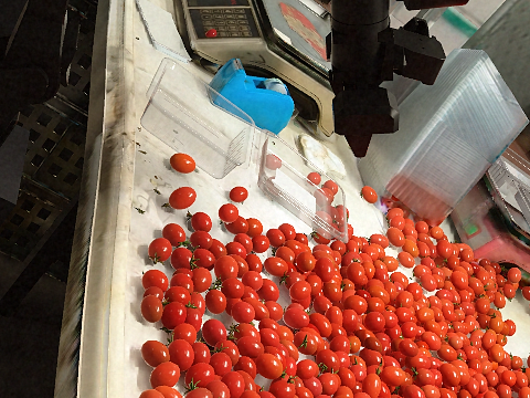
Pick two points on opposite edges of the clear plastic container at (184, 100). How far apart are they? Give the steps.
Actual size ≈ 34.6 cm
Edges: (149, 87), (347, 229)
Apparent size = √((347 - 149)² + (229 - 87)²) = 244 px
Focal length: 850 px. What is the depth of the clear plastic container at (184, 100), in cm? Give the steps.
Distance = focal length × actual size / apparent size = 850 × 34.6 / 244 = 120.5 cm
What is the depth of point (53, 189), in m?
1.948
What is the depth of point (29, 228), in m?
2.166
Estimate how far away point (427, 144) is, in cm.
144.9
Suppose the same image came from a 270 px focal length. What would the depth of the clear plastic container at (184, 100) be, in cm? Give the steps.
Distance = focal length × actual size / apparent size = 270 × 34.6 / 244 = 38.3 cm
